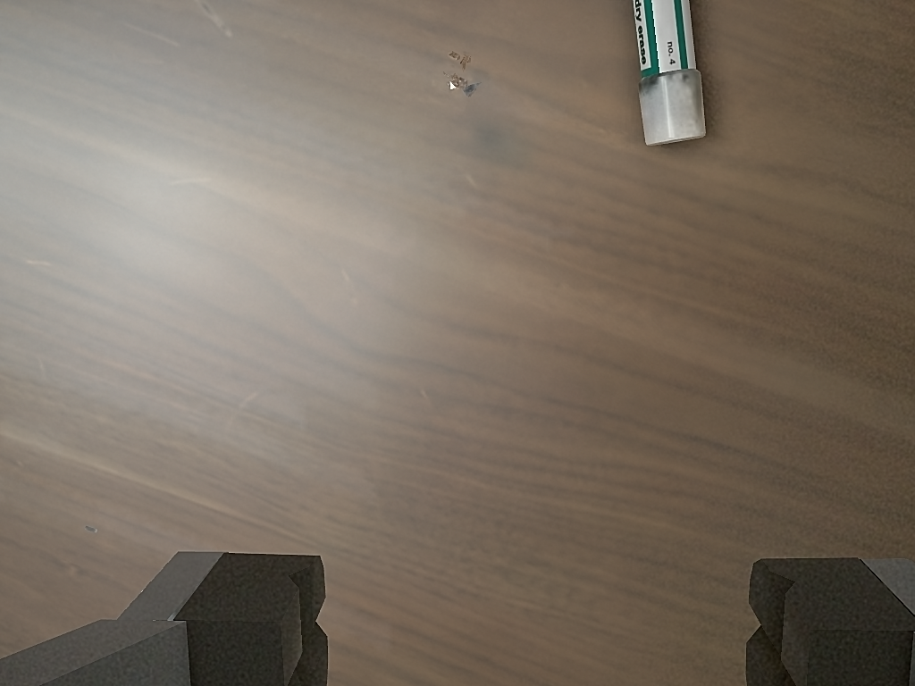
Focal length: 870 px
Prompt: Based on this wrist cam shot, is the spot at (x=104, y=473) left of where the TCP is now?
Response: Yes

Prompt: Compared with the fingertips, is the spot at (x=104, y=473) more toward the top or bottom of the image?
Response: Top

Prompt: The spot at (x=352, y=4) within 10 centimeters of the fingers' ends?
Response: No

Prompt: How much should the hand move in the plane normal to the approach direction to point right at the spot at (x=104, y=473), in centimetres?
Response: Left: 14 centimeters, down: 6 centimeters

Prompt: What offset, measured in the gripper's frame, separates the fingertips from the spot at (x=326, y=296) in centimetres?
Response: Left: 6 centimeters, up: 1 centimeter and forward: 20 centimeters

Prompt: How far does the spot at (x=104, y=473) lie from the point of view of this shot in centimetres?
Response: 31 centimeters

